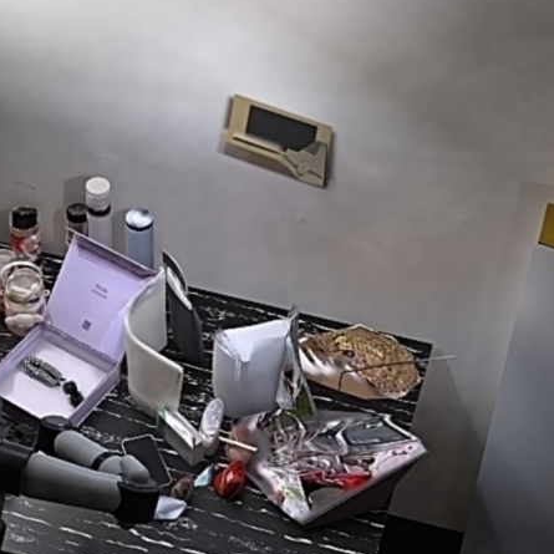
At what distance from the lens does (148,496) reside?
2.783 meters

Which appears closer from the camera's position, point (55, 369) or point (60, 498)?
point (60, 498)

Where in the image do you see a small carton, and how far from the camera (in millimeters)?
[182, 433], 3426 millimeters

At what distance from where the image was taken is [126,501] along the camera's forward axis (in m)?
2.778

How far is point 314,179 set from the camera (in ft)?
11.407

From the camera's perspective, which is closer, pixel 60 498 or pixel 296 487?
pixel 60 498

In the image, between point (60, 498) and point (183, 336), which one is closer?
point (60, 498)

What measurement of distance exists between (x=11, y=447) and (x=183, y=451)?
73.2 centimetres

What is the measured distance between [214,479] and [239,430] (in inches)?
4.81

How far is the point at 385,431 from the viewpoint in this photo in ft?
11.152

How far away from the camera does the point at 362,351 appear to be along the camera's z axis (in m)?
3.709

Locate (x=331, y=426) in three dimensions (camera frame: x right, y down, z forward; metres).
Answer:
(0.118, 0.322, 3.431)

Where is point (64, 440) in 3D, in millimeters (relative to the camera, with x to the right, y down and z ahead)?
(-398, 305, 2976)

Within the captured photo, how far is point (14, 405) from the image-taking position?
3.486 metres

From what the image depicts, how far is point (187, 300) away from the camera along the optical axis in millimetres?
3504

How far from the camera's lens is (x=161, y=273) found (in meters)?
3.520

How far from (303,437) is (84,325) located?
580mm

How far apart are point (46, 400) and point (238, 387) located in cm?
44.5

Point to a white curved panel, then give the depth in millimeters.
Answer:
[142, 316], 3536 millimeters

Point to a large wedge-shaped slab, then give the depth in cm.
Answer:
[338,474], 336.4 cm
